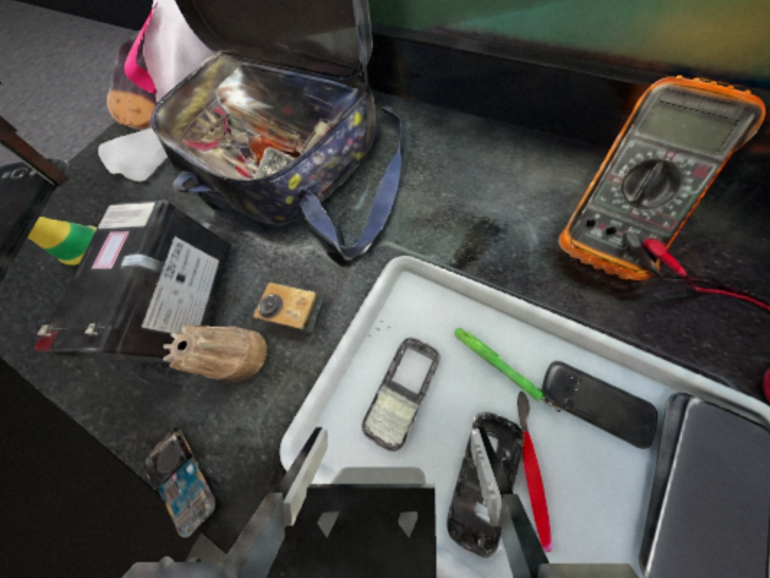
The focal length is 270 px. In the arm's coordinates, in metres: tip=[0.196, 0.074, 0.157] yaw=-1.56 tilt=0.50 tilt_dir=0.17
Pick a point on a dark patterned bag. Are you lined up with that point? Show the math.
Dark patterned bag: at (322, 25)
Where the gripper would land: (419, 416)
Error right in the picture ~ -0.103 m
Error up in the picture ~ 0.430 m
Picture right, in the arm's axes = (cos(yaw), sin(yaw)) = (cos(-1.56), sin(-1.56)) = (0.011, -1.000)
Picture up, in the arm's axes = (-sin(yaw), cos(yaw)) = (1.000, 0.011)
Move = error right * picture right + error up * picture up = -0.103 * (0.011, -1.000) + 0.430 * (1.000, 0.011) = (0.429, 0.108) m
Target = tip + move = (0.196, 0.074) + (0.429, 0.108) = (0.625, 0.182) m
Length of the move = sqrt(0.429**2 + 0.108**2) = 0.442 m
Lined up (within 0.02 m)? 0.442 >= 0.02, so no
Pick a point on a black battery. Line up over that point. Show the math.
Black battery: at (153, 263)
Where the gripper would land: (419, 416)
Error right in the picture ~ -0.252 m
Error up in the picture ~ 0.139 m
Picture right, in the arm's axes = (cos(yaw), sin(yaw)) = (cos(-1.56), sin(-1.56)) = (0.011, -1.000)
Picture up, in the arm's axes = (-sin(yaw), cos(yaw)) = (1.000, 0.011)
Move = error right * picture right + error up * picture up = -0.252 * (0.011, -1.000) + 0.139 * (1.000, 0.011) = (0.136, 0.254) m
Target = tip + move = (0.196, 0.074) + (0.136, 0.254) = (0.332, 0.328) m
Length of the move = sqrt(0.136**2 + 0.254**2) = 0.288 m
Lined up to begin with (within 0.02 m)? 0.288 >= 0.02, so no
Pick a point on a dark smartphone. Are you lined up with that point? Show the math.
Dark smartphone: at (697, 554)
Where the gripper would land: (419, 416)
Error right in the picture ~ 0.204 m
Error up in the picture ~ -0.087 m
Picture right, in the arm's axes = (cos(yaw), sin(yaw)) = (cos(-1.56), sin(-1.56)) = (0.011, -1.000)
Picture up, in the arm's axes = (-sin(yaw), cos(yaw)) = (1.000, 0.011)
Move = error right * picture right + error up * picture up = 0.204 * (0.011, -1.000) + (-0.087) * (1.000, 0.011) = (-0.085, -0.205) m
Target = tip + move = (0.196, 0.074) + (-0.085, -0.205) = (0.111, -0.131) m
Length of the move = sqrt((-0.085)**2 + (-0.205)**2) = 0.222 m
Lined up (within 0.02 m)? 0.222 >= 0.02, so no
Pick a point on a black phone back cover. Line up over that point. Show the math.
Black phone back cover: at (624, 418)
Where the gripper would land: (419, 416)
Error right in the picture ~ 0.186 m
Error up in the picture ~ 0.000 m
Picture right, in the arm's axes = (cos(yaw), sin(yaw)) = (cos(-1.56), sin(-1.56)) = (0.011, -1.000)
Picture up, in the arm's axes = (-sin(yaw), cos(yaw)) = (1.000, 0.011)
Move = error right * picture right + error up * picture up = 0.186 * (0.011, -1.000) + 0.000 * (1.000, 0.011) = (0.002, -0.186) m
Target = tip + move = (0.196, 0.074) + (0.002, -0.186) = (0.198, -0.112) m
Length of the move = sqrt(0.002**2 + (-0.186)**2) = 0.186 m
Lined up to begin with (within 0.02 m)? 0.186 >= 0.02, so no
